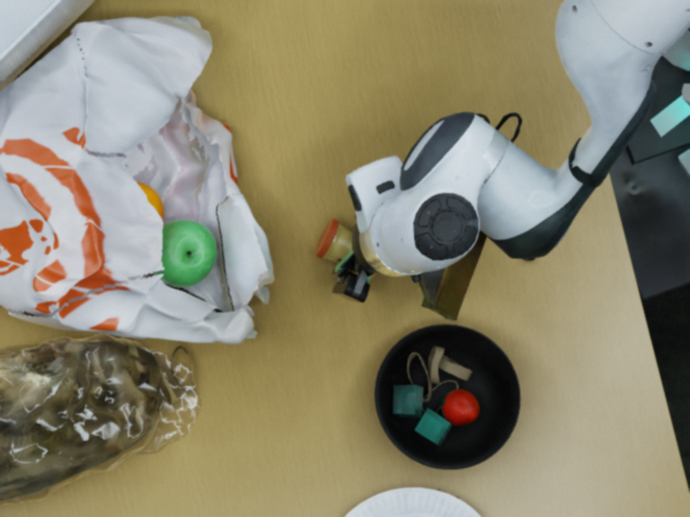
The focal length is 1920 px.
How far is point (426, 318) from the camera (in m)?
2.314
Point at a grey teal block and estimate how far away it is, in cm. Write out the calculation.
Location: (410, 405)
Opposite edges: (407, 385), (407, 417)
Size in pixels = 417 - 385 = 32 px
Real size ≈ 3.8 cm
Distance from the camera = focal length · real size / size in pixels = 1920 · 3.8 / 32 = 228.0 cm
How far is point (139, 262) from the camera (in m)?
2.171
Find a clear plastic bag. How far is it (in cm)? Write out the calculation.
Location: (81, 402)
Opposite edges: (82, 338), (103, 471)
Size in pixels = √((103 - 82)² + (471 - 338)²) = 135 px
Real size ≈ 15.4 cm
Distance from the camera = focal length · real size / size in pixels = 1920 · 15.4 / 135 = 219.0 cm
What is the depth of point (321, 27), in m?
2.365
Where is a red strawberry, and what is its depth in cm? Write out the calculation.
Location: (458, 407)
Opposite edges: (446, 394), (473, 421)
Size in pixels = √((473 - 446)² + (421 - 394)²) = 38 px
Real size ≈ 4.6 cm
Distance from the camera = focal length · real size / size in pixels = 1920 · 4.6 / 38 = 232.4 cm
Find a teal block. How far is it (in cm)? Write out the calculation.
Location: (428, 427)
Opposite edges: (421, 419), (446, 435)
Size in pixels = √((446 - 421)² + (435 - 419)²) = 30 px
Real size ≈ 3.5 cm
Distance from the camera = focal length · real size / size in pixels = 1920 · 3.5 / 30 = 224.0 cm
